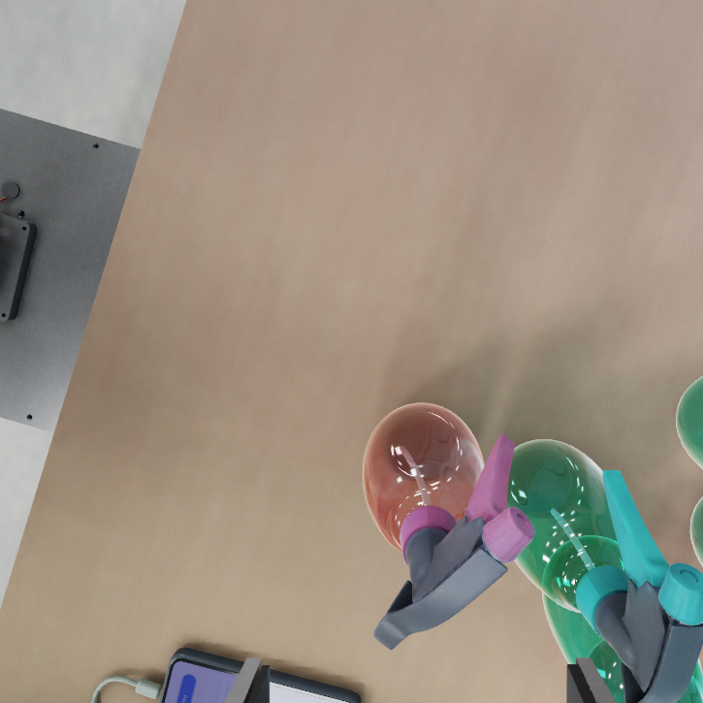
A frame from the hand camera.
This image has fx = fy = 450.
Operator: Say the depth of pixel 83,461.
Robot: Approx. 41.0 cm
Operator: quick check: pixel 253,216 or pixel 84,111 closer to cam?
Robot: Pixel 253,216
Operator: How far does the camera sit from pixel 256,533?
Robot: Approx. 39.9 cm
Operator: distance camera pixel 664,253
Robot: Approx. 31.6 cm
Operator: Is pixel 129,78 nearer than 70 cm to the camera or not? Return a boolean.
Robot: False
